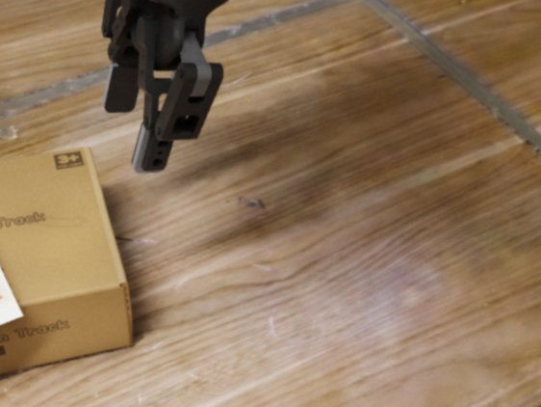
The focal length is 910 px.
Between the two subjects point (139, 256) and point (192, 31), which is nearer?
point (192, 31)

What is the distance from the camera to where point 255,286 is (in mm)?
700

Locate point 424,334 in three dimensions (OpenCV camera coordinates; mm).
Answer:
(114, 97, 677)

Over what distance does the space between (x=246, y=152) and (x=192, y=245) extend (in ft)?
0.39

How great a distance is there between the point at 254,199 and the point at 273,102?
5.05 inches

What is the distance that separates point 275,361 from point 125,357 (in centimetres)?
10.7

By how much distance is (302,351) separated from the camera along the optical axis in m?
0.66

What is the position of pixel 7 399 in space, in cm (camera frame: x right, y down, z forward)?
(-17.9, 13.4, 62.0)

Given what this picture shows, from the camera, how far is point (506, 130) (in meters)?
0.84

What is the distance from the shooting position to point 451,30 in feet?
3.12

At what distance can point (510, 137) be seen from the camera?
83.7 centimetres

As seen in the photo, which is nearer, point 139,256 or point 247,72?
point 139,256

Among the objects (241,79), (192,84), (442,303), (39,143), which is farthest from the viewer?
(241,79)

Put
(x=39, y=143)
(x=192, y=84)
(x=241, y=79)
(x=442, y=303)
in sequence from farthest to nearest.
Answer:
(x=241, y=79) → (x=39, y=143) → (x=442, y=303) → (x=192, y=84)

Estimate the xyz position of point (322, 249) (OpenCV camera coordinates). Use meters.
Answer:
(0.041, 0.037, 0.730)

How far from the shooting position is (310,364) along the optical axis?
2.142 feet

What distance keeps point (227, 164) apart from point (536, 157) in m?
0.28

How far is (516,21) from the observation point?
3.176ft

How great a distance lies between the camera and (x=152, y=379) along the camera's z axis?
637mm

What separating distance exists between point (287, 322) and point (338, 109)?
253 mm

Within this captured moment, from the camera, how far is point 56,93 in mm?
849

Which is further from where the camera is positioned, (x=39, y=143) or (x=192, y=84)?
(x=39, y=143)

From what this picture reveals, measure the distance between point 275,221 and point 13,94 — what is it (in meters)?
0.28
